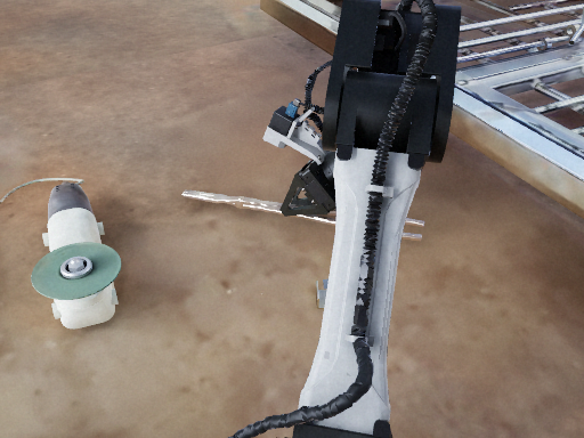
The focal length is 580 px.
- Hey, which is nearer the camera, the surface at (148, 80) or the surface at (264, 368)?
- the surface at (264, 368)
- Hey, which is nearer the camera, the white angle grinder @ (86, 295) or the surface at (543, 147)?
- the white angle grinder @ (86, 295)
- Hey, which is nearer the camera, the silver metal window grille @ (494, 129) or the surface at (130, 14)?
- the silver metal window grille @ (494, 129)
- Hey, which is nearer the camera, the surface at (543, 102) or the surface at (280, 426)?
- the surface at (280, 426)
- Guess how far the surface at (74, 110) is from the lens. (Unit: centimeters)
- 110.5 centimeters
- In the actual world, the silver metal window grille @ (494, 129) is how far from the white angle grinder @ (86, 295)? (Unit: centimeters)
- 57.3 centimeters
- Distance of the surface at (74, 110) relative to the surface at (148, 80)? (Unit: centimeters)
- 18.3 centimeters
